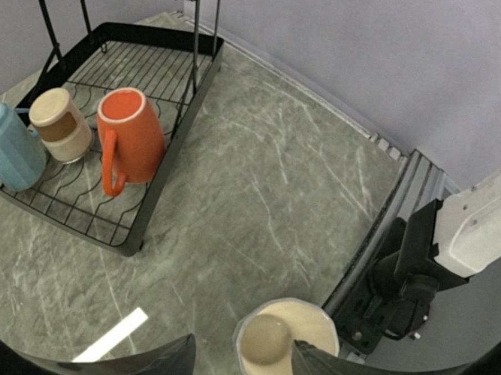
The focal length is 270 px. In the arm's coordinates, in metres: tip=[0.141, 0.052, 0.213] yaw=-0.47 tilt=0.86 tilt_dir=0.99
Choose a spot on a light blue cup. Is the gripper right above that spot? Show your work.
Light blue cup: pixel (10, 154)
Where the gripper would land: (221, 324)
Offset right in the image: about -0.279 m
Offset up in the image: about 0.145 m
Image right, in the arm's axes = (cos(yaw), sin(yaw)) = (cos(-0.47), sin(-0.47)) = (0.892, -0.453)
Image up, in the arm's axes = (-sin(yaw), cos(yaw)) = (0.453, 0.892)
Move = offset right * image right + offset up * image up = -0.279 * (0.892, -0.453) + 0.145 * (0.453, 0.892) = (-0.183, 0.256) m
New position = tip + move = (0.141, 0.052) + (-0.183, 0.256) = (-0.042, 0.308) m
Distance to move = sqrt((-0.183)^2 + 0.256^2) = 0.315 m
Lined up (within 0.02 m)? 0.315 >= 0.02, so no
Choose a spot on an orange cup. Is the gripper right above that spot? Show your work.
Orange cup: pixel (131, 119)
Where the gripper would land: (221, 324)
Offset right in the image: about -0.106 m
Offset up in the image: about 0.182 m
Image right, in the arm's axes = (cos(yaw), sin(yaw)) = (cos(-0.47), sin(-0.47)) = (0.892, -0.453)
Image up, in the arm's axes = (-sin(yaw), cos(yaw)) = (0.453, 0.892)
Move = offset right * image right + offset up * image up = -0.106 * (0.892, -0.453) + 0.182 * (0.453, 0.892) = (-0.012, 0.210) m
New position = tip + move = (0.141, 0.052) + (-0.012, 0.210) = (0.129, 0.262) m
Distance to move = sqrt((-0.012)^2 + 0.210^2) = 0.210 m
Lined up (within 0.02 m)? 0.210 >= 0.02, so no
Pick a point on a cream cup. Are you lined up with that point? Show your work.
Cream cup: pixel (69, 146)
Where the gripper would land: (221, 324)
Offset right in the image: about -0.219 m
Offset up in the image: about 0.192 m
Image right, in the arm's axes = (cos(yaw), sin(yaw)) = (cos(-0.47), sin(-0.47)) = (0.892, -0.453)
Image up, in the arm's axes = (-sin(yaw), cos(yaw)) = (0.453, 0.892)
Move = offset right * image right + offset up * image up = -0.219 * (0.892, -0.453) + 0.192 * (0.453, 0.892) = (-0.108, 0.270) m
New position = tip + move = (0.141, 0.052) + (-0.108, 0.270) = (0.033, 0.322) m
Distance to move = sqrt((-0.108)^2 + 0.270^2) = 0.291 m
Lined up (within 0.02 m)? 0.291 >= 0.02, so no
